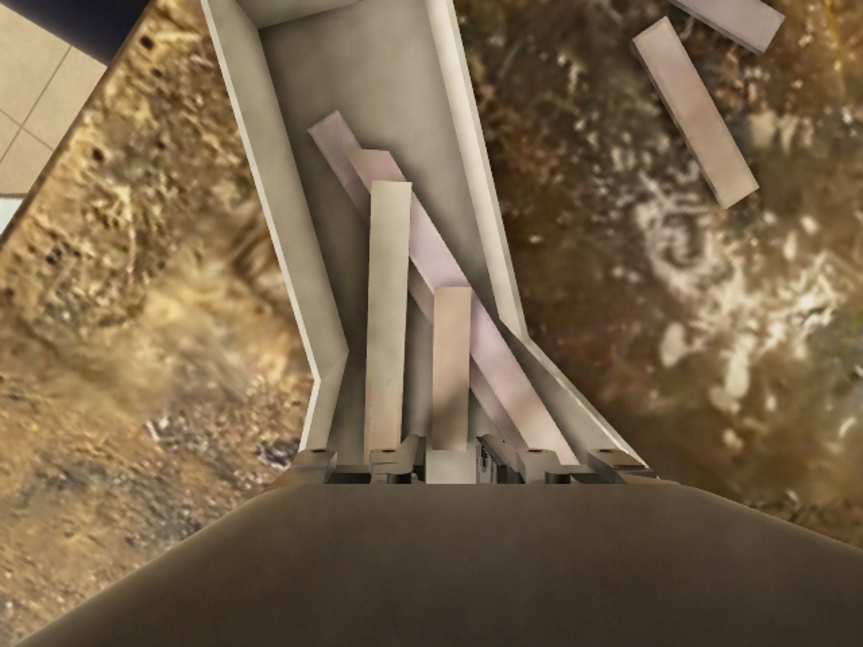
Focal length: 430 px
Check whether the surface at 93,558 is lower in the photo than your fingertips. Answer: Yes.
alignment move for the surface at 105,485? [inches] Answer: 6.4 in to the left and 0.6 in down.
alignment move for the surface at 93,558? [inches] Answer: 6.8 in to the left and 2.0 in down.
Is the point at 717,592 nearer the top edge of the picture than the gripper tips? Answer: No.
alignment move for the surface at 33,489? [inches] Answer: 7.7 in to the left and 0.7 in down.
